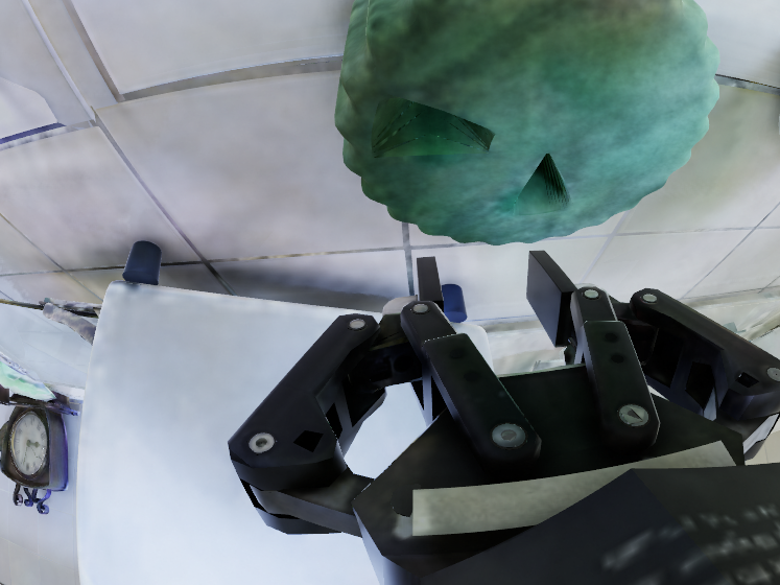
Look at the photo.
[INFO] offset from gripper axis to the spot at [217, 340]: left 126 mm, then down 39 mm
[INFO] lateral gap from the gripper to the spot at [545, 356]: right 104 mm
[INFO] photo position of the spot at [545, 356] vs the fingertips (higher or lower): lower
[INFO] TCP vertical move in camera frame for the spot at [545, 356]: down
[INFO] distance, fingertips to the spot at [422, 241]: 51 mm
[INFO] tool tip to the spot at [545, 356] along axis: 174 mm
